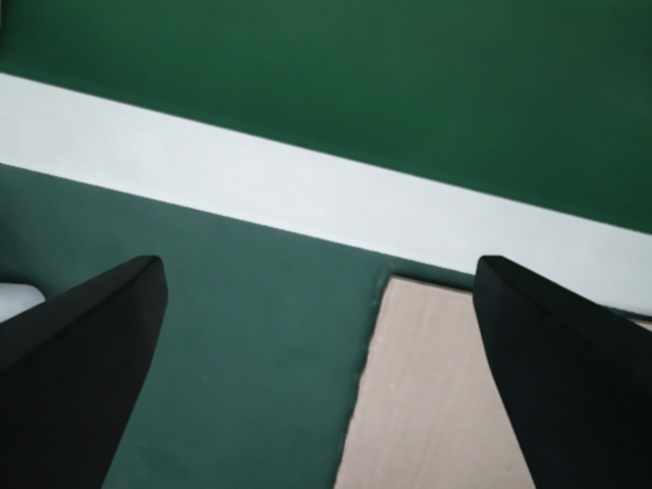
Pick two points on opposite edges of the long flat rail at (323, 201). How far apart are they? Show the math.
True size ≈ 4.0 cm
Edge pixels: (315, 237), (335, 154)
Size in pixels = √((335 - 315)² + (237 - 154)²) = 85 px
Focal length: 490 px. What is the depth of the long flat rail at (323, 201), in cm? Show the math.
Depth = focal length · true size / size in pixels = 490 · 4.0 / 85 = 23.1 cm
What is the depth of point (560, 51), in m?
0.20
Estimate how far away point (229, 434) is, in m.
0.28
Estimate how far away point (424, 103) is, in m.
0.21
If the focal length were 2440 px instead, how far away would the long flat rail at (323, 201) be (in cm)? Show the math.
Depth = focal length · true size / size in pixels = 2440 · 4.0 / 85 = 114.8 cm
